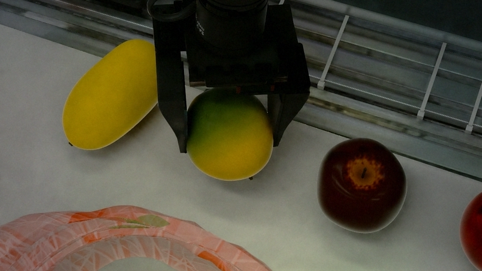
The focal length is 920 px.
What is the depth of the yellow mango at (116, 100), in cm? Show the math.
Physical span ~ 6.7 cm
Opposite edges: (89, 69), (136, 124)
Span in the image = sqrt((136 - 89)**2 + (124 - 69)**2) = 72 px
Distance from the camera = focal length * physical span / span in the image = 920 * 6.7 / 72 = 85.6 cm
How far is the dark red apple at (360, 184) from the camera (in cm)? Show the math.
Physical span ~ 7.9 cm
Opposite edges: (346, 229), (376, 140)
Span in the image = sqrt((376 - 346)**2 + (229 - 140)**2) = 94 px
Distance from the camera = focal length * physical span / span in the image = 920 * 7.9 / 94 = 77.3 cm
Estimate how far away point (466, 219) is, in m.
0.76
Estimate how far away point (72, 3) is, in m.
0.96
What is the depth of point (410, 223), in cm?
82.6
